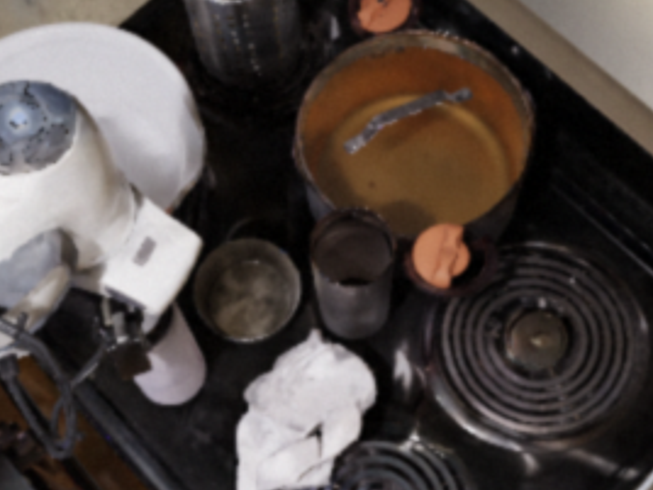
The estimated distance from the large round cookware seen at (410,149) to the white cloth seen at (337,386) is twenty-four centimetres.
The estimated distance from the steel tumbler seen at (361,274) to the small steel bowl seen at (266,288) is ten centimetres.
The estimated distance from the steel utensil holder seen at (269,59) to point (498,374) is forty-one centimetres.
